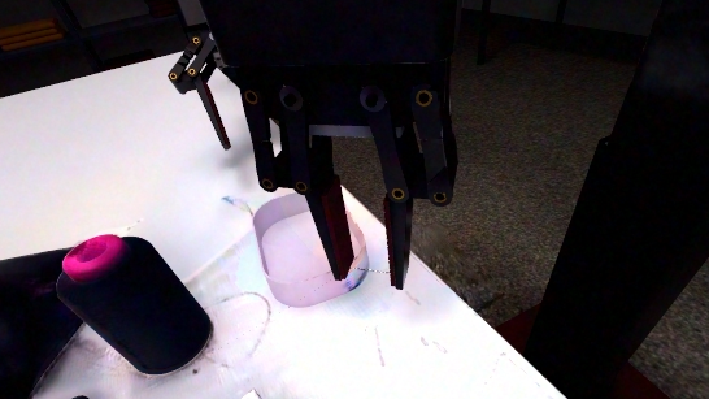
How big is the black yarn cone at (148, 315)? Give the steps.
Physical span ≈ 11.3 cm
Endpoints: (77, 244), (191, 358)
Span in the image = √((191 - 77)² + (358 - 244)²) = 161 px
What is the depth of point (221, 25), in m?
0.129
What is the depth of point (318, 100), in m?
0.149
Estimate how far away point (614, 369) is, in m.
0.788
